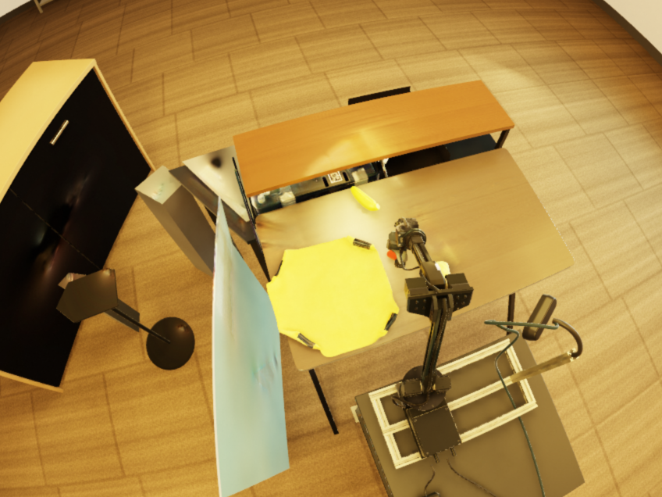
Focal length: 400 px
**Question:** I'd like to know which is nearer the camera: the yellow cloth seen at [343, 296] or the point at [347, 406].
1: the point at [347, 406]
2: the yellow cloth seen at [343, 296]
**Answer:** 2

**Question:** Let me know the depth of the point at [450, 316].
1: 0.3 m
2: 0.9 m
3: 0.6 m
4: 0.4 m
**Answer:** 3

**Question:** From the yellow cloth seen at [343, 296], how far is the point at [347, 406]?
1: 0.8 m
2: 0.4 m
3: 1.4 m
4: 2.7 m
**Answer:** 1

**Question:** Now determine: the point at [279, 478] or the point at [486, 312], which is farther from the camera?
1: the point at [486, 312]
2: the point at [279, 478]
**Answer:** 1

